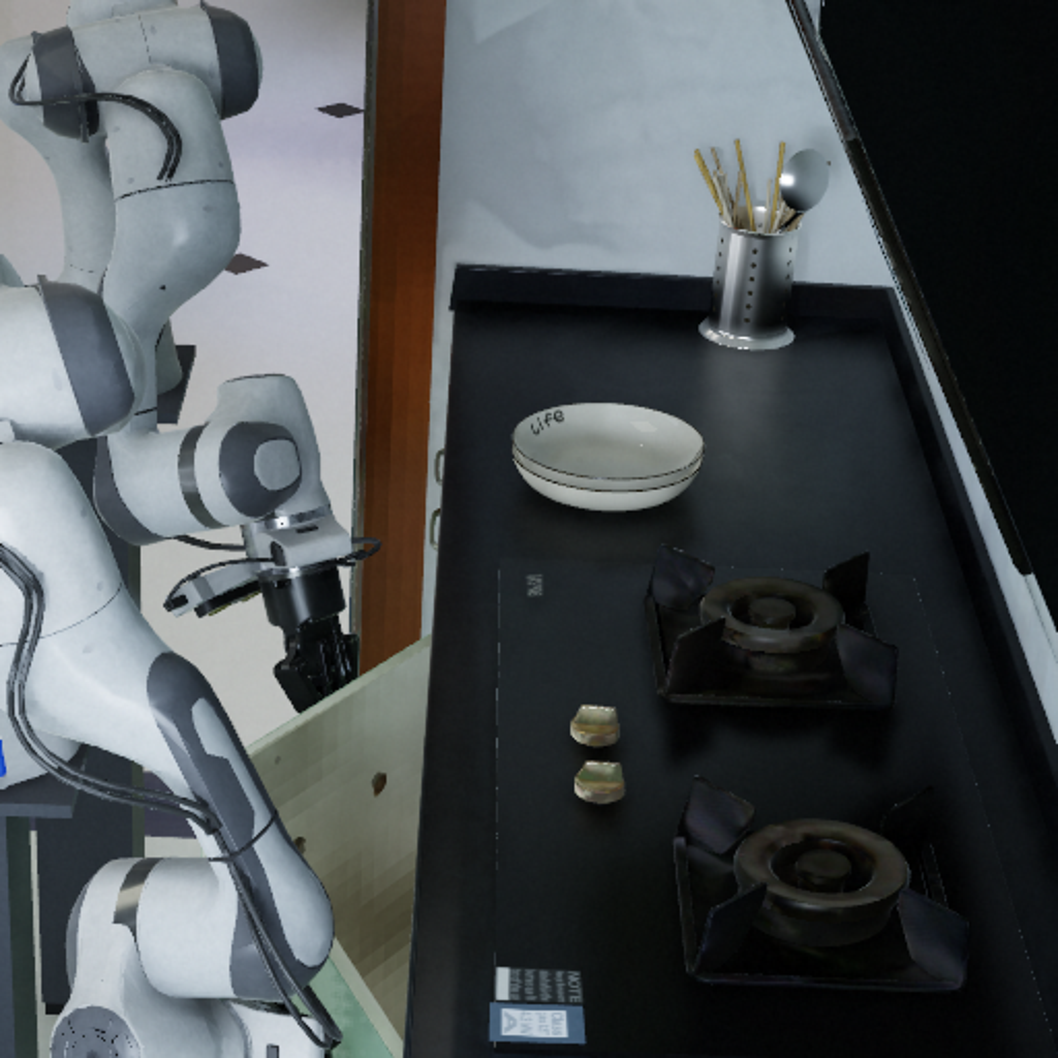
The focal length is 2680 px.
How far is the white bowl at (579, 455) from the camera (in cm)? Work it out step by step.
Real size ≈ 19.9 cm
Edges: (515, 446), (704, 446)
Size in the image = 704 − 515 = 189 px
Depth = focal length × real size / size in the image = 2680 × 19.9 / 189 = 282.2 cm
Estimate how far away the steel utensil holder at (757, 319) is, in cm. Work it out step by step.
Real size ≈ 17.6 cm
Edges: (744, 349), (755, 206)
Size in the image = √((755 − 744)² + (349 − 206)²) = 143 px
Depth = focal length × real size / size in the image = 2680 × 17.6 / 143 = 329.8 cm
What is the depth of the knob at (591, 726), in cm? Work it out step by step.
Real size ≈ 4.3 cm
Edges: (570, 726), (619, 726)
Size in the image = 619 − 570 = 49 px
Depth = focal length × real size / size in the image = 2680 × 4.3 / 49 = 235.2 cm
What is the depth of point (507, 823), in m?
2.202
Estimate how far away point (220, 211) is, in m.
2.397
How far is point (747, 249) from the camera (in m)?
3.157
